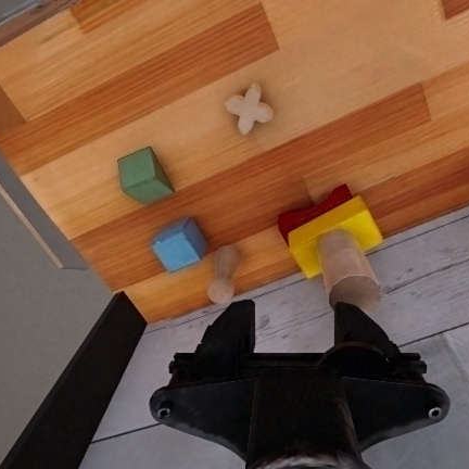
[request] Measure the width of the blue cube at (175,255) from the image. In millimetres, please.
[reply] 39
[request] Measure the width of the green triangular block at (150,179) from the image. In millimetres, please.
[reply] 33
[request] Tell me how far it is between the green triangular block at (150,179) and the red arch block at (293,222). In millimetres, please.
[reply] 110
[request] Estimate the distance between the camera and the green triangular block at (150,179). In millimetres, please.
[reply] 278
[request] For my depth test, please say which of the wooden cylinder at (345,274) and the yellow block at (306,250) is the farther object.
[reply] yellow block
